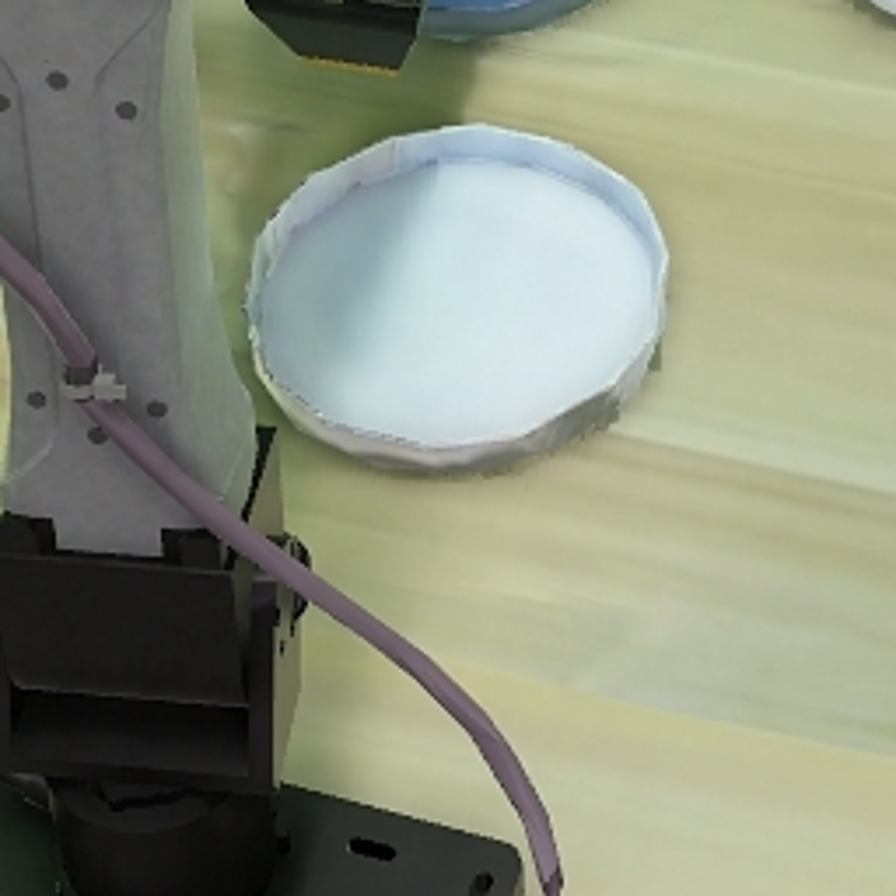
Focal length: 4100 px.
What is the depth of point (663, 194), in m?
1.404
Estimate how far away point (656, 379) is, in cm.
135.0
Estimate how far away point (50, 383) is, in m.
1.062
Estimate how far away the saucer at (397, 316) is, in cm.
138.0
